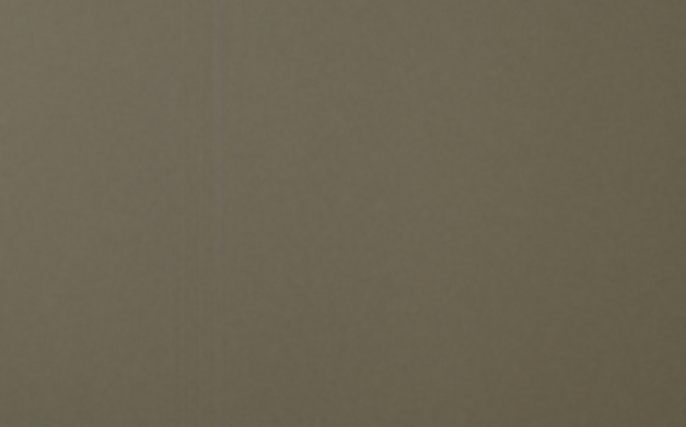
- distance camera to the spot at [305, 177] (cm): 29
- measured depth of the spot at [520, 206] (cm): 28
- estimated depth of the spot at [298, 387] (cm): 30
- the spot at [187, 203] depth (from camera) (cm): 28
